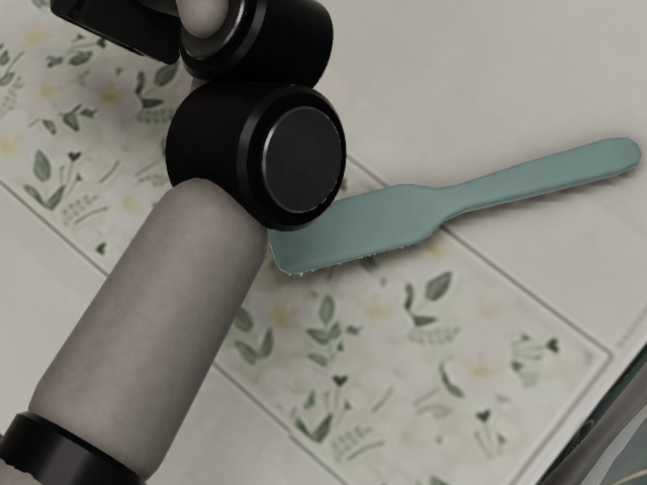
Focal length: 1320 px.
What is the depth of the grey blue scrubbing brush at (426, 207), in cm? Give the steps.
Real span ≈ 22.6 cm
Endpoints: (272, 251), (639, 148)
Apparent span = √((639 − 272)² + (251 − 148)²) = 381 px
Distance = focal length × real span ÷ apparent span = 1320 × 22.6 ÷ 381 = 78.3 cm
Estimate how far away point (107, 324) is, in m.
0.540
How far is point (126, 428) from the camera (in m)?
0.524
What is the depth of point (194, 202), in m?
0.558
